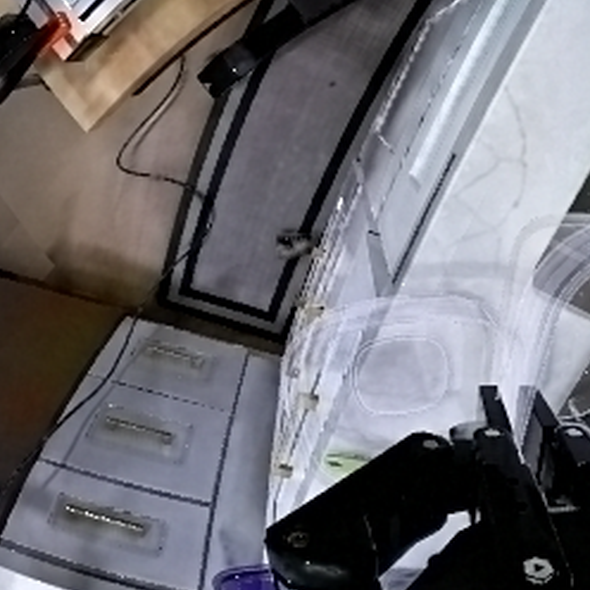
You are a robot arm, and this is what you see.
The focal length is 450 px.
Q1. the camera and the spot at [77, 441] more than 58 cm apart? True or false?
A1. True.

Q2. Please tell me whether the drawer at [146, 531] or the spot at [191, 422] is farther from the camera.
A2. The spot at [191, 422].

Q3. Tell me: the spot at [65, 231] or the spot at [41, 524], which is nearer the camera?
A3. The spot at [41, 524].

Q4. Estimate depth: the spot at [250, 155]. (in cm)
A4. About 115.8 cm.

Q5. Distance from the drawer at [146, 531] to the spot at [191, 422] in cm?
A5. About 29.5 cm.

